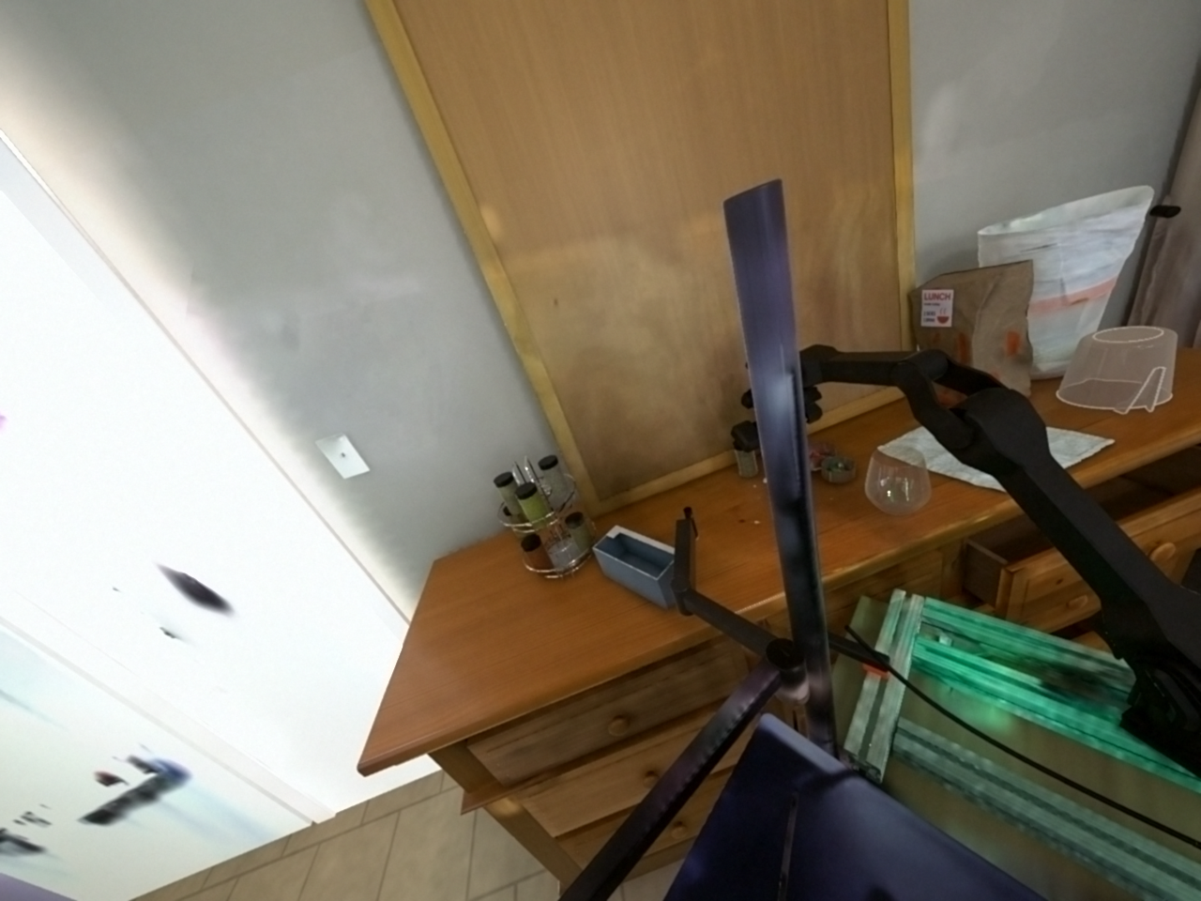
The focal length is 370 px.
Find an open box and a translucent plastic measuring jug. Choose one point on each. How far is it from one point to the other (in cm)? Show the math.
Open box: pixel (615, 552), depth ≈ 77.5 cm
Translucent plastic measuring jug: pixel (1125, 363), depth ≈ 66.2 cm
Difference across the image ≈ 97.9 cm
Depth difference = 77.5 - 66.2 = 11.3 cm
Total distance = sqrt(difference across the image^2 + depth difference^2) = sqrt(97.9^2 + 11.3^2) = 98.5 cm
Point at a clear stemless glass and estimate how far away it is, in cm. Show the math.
Location: (909, 482)
Opposite edges: (898, 446), (898, 515)
Apparent size = 515 - 446 = 69 px
Real size ≈ 12.0 cm
Depth = focal length * real size / apparent size = 370 * 12.0 / 69 = 64.3 cm
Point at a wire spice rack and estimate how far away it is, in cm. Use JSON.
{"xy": [570, 555], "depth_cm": 84.8}
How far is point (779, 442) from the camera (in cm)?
25.7
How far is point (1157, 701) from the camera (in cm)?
35.0
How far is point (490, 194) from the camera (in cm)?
68.8
